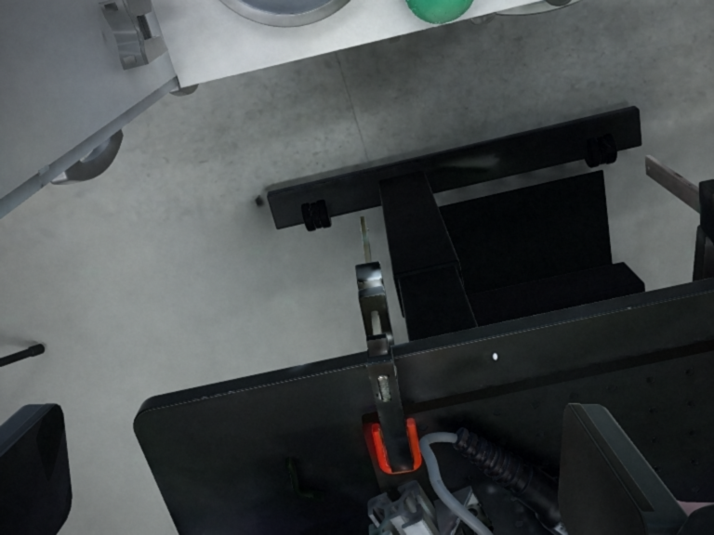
**Out of pixel (16, 311) and pixel (397, 212), which one is the farther away?**
pixel (16, 311)

**Estimate how far from the lens pixel (512, 110) is. [centimetres] Leave out the unit.**
109.5

**Which is closer to where the photo was taken from, pixel (555, 254) or pixel (448, 517)?**
pixel (448, 517)

**does pixel (302, 13) exceed 40 centimetres in distance from the camera**
Yes.

**In this photo, does pixel (495, 66) lie less than 200 centimetres from the point the shot was taken from?**
Yes.

**Estimate how far pixel (512, 110) lies from pixel (495, 66) in the physical scene. [centimetres] Leave out the unit.**
7.6

**Between pixel (555, 254) and pixel (16, 311), what's the distance? [centimetres] Leave out the unit.**
93.9

**What is the true 3D distance from pixel (302, 13) to pixel (397, 212)? [centimetres] Leave out the unit.**
39.3

